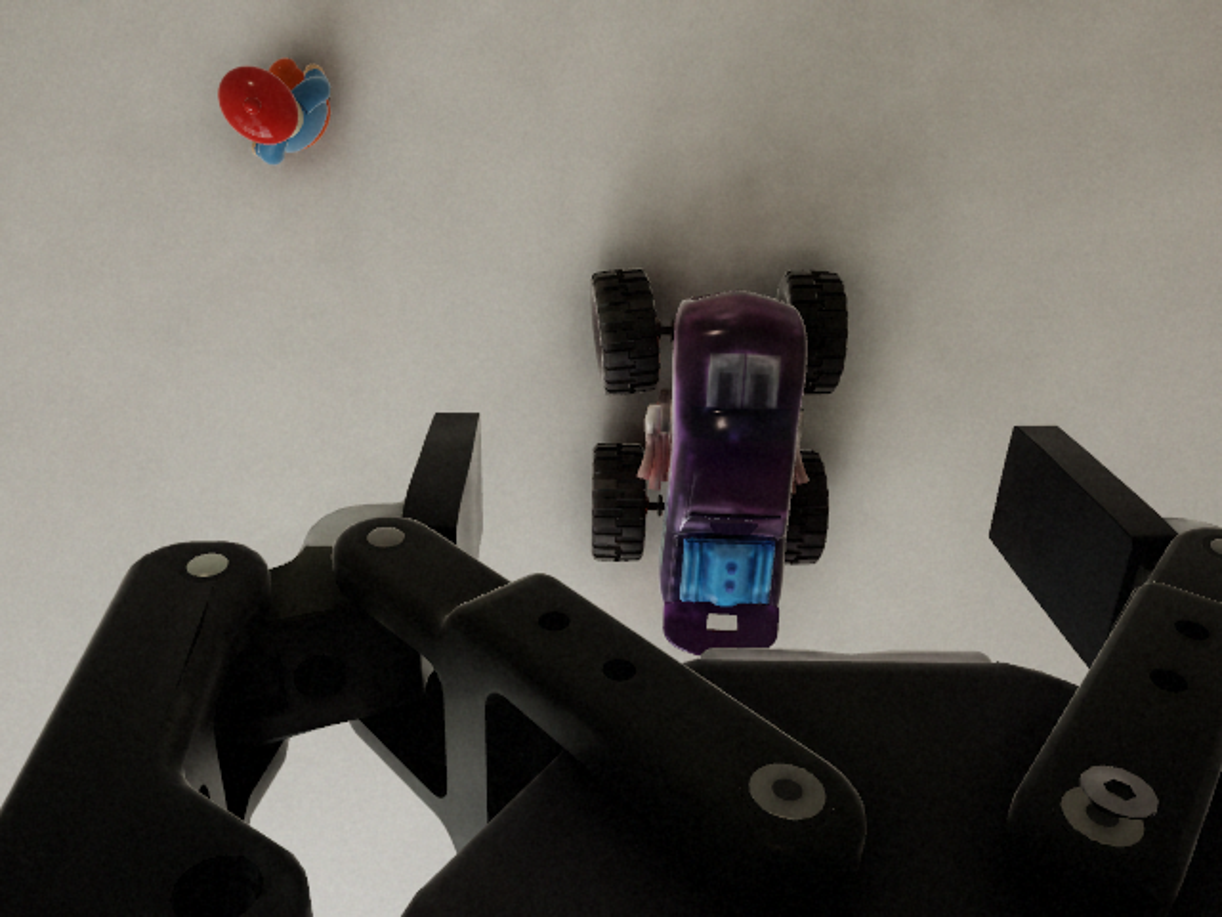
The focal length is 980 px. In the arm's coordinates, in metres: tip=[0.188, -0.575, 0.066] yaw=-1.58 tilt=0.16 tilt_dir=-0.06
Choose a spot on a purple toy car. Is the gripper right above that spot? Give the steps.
Purple toy car: pixel (760, 470)
Going straight down, the gripper lands at: (716, 411)
Error right in the image ≈ 0.009 m
Error up in the image ≈ -0.011 m
Image right, in the arm's axes = (cos(yaw), sin(yaw)) = (cos(-1.58), sin(-1.58)) = (-0.009, -1.000)
Image up, in the arm's axes = (-sin(yaw), cos(yaw)) = (1.000, -0.009)
Move = error right × image right + error up × image up = 0.009 × (-0.009, -1.000) + (-0.011) × (1.000, -0.009) = (-0.011, -0.009) m
Goal = tip + move = (0.188, -0.575) + (-0.011, -0.009) = (0.177, -0.584) m
Distance to move = √((-0.011)² + (-0.009)²) = 0.014 m
Lined up (within 0.02 m)? 0.014 < 0.02, so yes
